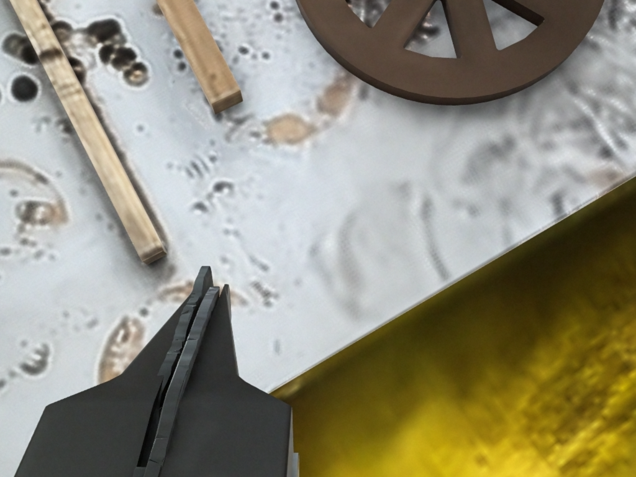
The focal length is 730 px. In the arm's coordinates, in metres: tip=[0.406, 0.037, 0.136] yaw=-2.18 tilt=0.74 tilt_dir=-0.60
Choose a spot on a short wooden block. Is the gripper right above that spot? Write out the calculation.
Short wooden block: at (187, 13)
Spot straight below the gripper: (279, 356)
Error right in the picture: about -0.037 m
Error up in the picture: about 0.130 m
Picture right, in the arm's axes = (cos(yaw), sin(yaw)) = (cos(-2.18), sin(-2.18)) = (-0.572, -0.820)
Picture up, in the arm's axes = (-sin(yaw), cos(yaw)) = (0.820, -0.572)
Move = error right * picture right + error up * picture up = -0.037 * (-0.572, -0.820) + 0.130 * (0.820, -0.572) = (0.128, -0.044) m
Goal = tip + move = (0.406, 0.037) + (0.128, -0.044) = (0.534, -0.007) m
Distance to move = sqrt(0.128^2 + (-0.044)^2) = 0.135 m
Lined up (within 0.02 m)? 0.135 >= 0.02, so no
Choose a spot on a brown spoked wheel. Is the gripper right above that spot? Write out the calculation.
Brown spoked wheel: at (481, 66)
Spot straight below the gripper: (279, 356)
Error right in the picture: about 0.077 m
Error up in the picture: about 0.110 m
Picture right, in the arm's axes = (cos(yaw), sin(yaw)) = (cos(-2.18), sin(-2.18)) = (-0.572, -0.820)
Picture up, in the arm's axes = (-sin(yaw), cos(yaw)) = (0.820, -0.572)
Move = error right * picture right + error up * picture up = 0.077 * (-0.572, -0.820) + 0.110 * (0.820, -0.572) = (0.046, -0.126) m
Goal = tip + move = (0.406, 0.037) + (0.046, -0.126) = (0.452, -0.089) m
Distance to move = sqrt(0.046^2 + (-0.126)^2) = 0.134 m
Lined up (within 0.02 m)? 0.134 >= 0.02, so no
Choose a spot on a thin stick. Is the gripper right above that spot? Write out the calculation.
Thin stick: at (84, 112)
Spot straight below the gripper: (279, 356)
Error right in the picture: about -0.076 m
Error up in the picture: about 0.091 m
Picture right, in the arm's axes = (cos(yaw), sin(yaw)) = (cos(-2.18), sin(-2.18)) = (-0.572, -0.820)
Picture up, in the arm's axes = (-sin(yaw), cos(yaw)) = (0.820, -0.572)
Move = error right * picture right + error up * picture up = -0.076 * (-0.572, -0.820) + 0.091 * (0.820, -0.572) = (0.118, 0.010) m
Goal = tip + move = (0.406, 0.037) + (0.118, 0.010) = (0.524, 0.047) m
Distance to move = sqrt(0.118^2 + 0.010^2) = 0.118 m
Lined up (within 0.02 m)? 0.118 >= 0.02, so no
